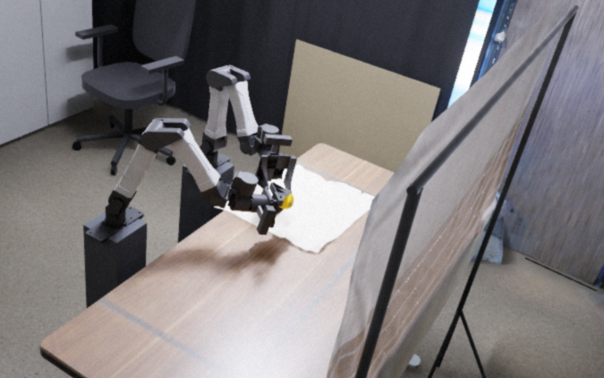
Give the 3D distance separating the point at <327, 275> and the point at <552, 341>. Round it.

6 ft

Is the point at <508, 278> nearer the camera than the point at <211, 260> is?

no

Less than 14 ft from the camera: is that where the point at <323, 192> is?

yes

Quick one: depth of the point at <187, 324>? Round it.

6 ft

